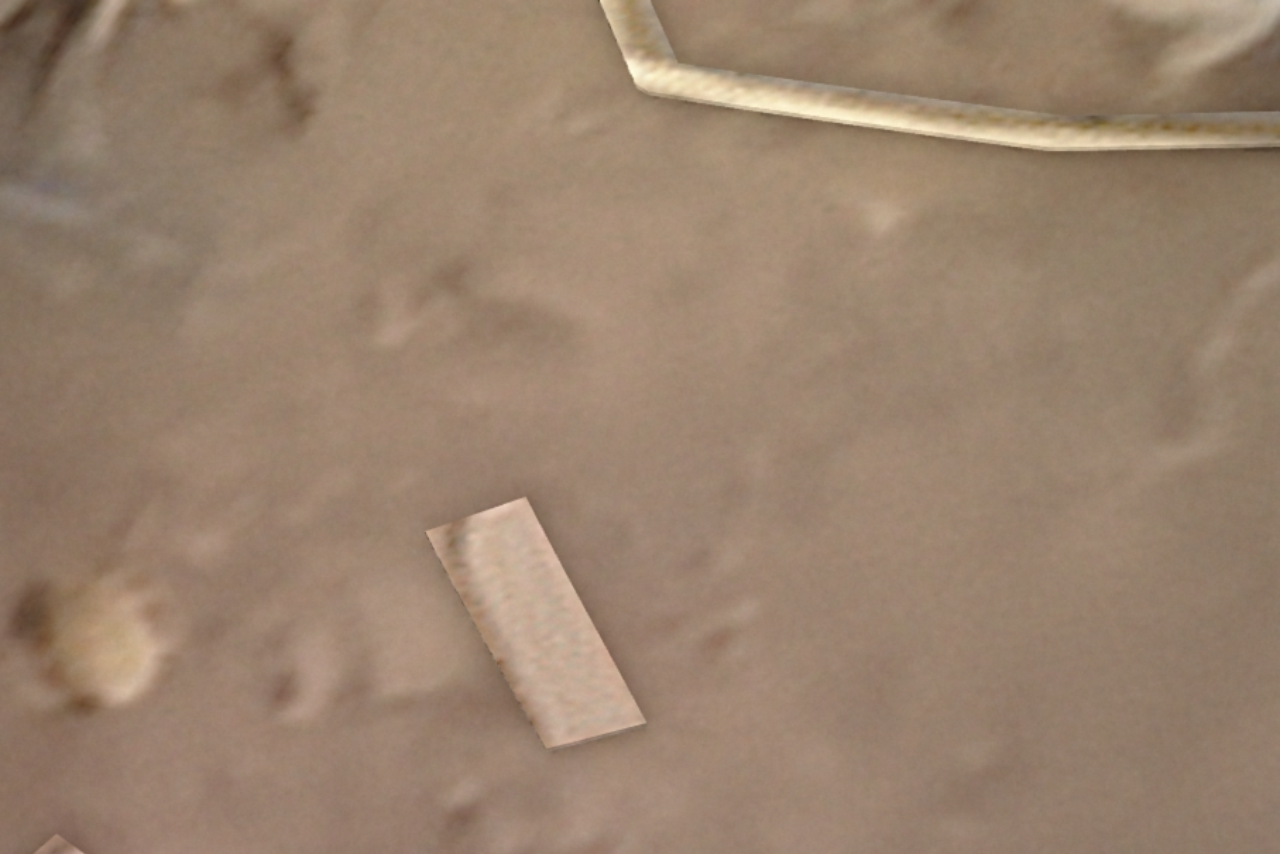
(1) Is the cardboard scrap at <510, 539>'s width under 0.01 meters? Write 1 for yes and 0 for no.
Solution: 0
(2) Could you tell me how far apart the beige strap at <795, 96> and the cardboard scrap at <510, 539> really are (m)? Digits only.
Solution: 0.144
